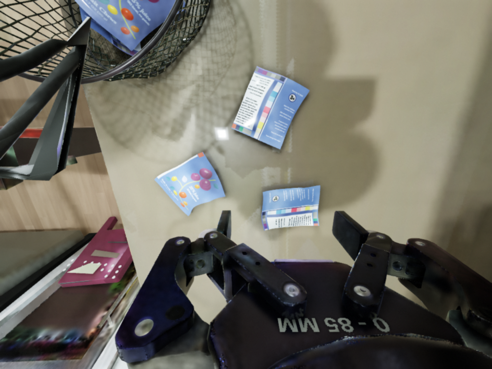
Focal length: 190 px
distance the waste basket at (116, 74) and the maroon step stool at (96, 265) 117.7 centimeters.
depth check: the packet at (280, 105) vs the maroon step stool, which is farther The maroon step stool.
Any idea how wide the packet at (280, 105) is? 6.3 centimeters.
